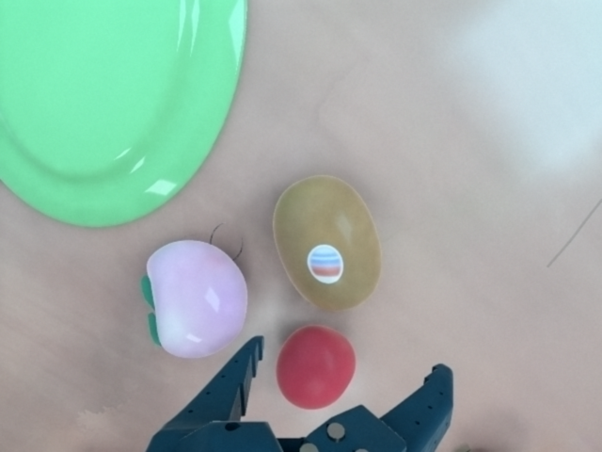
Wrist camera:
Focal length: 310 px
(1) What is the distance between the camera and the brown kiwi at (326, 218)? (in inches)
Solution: 6 inches.
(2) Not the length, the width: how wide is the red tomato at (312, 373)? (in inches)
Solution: 2 inches.
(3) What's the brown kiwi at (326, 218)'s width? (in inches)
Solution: 2 inches.
